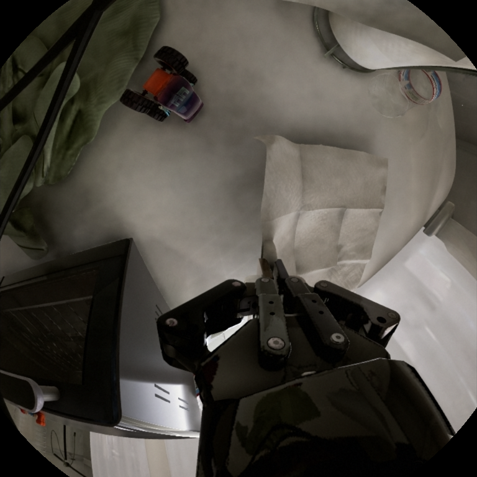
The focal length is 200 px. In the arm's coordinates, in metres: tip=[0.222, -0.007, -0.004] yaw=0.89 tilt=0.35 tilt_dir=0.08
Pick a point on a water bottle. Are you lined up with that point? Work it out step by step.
Water bottle: at (391, 86)
Going straight down, the gripper lands at: (241, 219)
Gap right in the image ≈ 0.159 m
Gap up in the image ≈ 0.197 m
Image right, in the arm's axes = (cos(yaw), sin(yaw)) = (cos(0.89), sin(0.89)) = (0.629, 0.777)
Image up, in the arm's axes = (-sin(yaw), cos(yaw)) = (-0.777, 0.629)
Move = gap right × image right + gap up × image up = 0.159 × (0.629, 0.777) + 0.197 × (-0.777, 0.629) = (-0.053, 0.247) m
Goal = tip + move = (0.222, -0.007) + (-0.053, 0.247) = (0.169, 0.240) m
Distance to move = √((-0.053)² + 0.247²) = 0.253 m
Lined up (within 0.02 m)? 0.253 ≥ 0.02, so no
